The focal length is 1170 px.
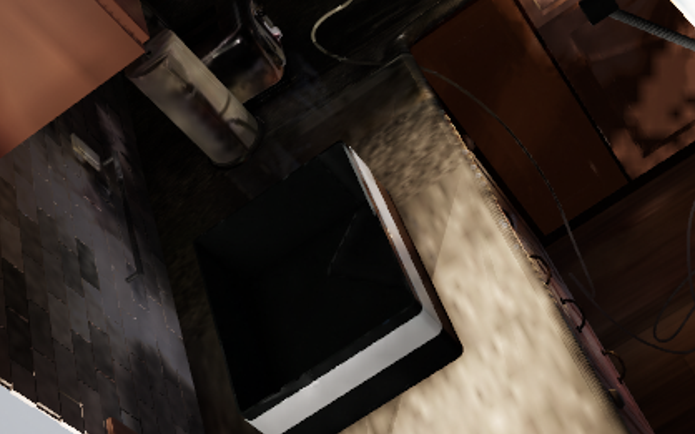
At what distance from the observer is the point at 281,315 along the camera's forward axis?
200.8 cm

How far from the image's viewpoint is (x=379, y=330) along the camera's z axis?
1686 millimetres

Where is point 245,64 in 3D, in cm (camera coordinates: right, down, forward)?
(-20.2, -30.3, 230.7)

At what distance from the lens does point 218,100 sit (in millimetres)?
2230

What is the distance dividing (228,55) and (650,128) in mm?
1008

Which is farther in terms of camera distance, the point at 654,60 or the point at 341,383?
the point at 654,60

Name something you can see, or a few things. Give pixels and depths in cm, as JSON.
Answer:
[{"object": "black rectangular box", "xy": [353, 283], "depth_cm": 196.2}, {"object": "paper towel roll", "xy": [226, 132], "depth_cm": 226.2}]

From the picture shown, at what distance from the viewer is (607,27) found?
243.9 centimetres

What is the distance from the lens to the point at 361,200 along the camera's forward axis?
2054mm

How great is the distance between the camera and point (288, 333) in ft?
6.484

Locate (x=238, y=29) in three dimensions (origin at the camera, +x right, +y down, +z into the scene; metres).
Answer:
(-0.212, -0.366, 2.269)

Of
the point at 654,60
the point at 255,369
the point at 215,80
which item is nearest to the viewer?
the point at 255,369

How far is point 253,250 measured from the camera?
6.759 ft

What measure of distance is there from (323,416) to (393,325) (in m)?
0.202

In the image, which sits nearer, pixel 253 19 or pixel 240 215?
pixel 240 215

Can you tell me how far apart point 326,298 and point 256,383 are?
200 mm

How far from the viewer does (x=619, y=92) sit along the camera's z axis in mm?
2576

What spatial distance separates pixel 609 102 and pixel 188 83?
96.3cm
